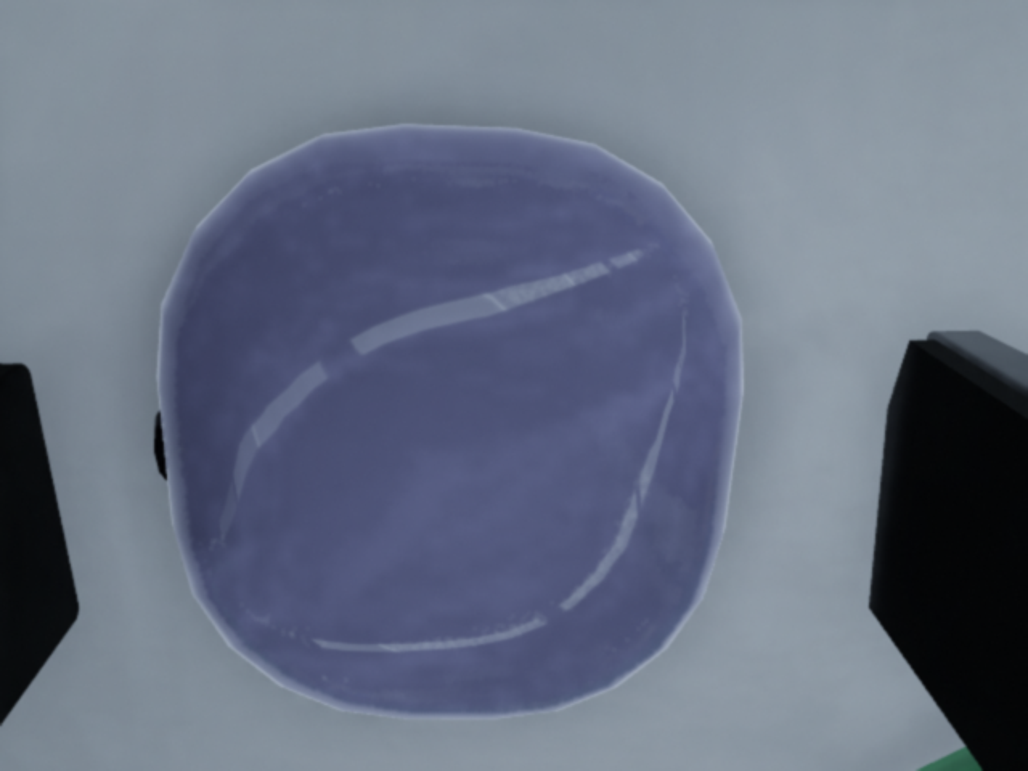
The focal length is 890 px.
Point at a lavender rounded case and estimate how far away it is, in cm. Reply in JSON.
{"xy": [354, 437], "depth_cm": 6.8}
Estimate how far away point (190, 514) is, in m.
0.074
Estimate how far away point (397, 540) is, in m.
0.071
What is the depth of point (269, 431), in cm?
6.9
